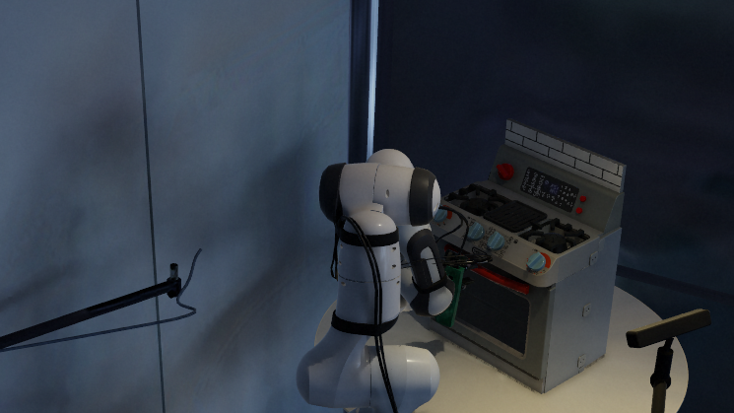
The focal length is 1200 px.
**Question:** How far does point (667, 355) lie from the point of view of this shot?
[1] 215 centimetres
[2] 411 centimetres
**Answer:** 1

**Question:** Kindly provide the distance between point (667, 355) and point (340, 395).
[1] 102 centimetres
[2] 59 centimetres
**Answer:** 2

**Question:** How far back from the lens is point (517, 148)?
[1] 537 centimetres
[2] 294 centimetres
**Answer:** 2

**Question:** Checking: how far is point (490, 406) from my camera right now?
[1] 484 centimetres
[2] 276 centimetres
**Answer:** 2

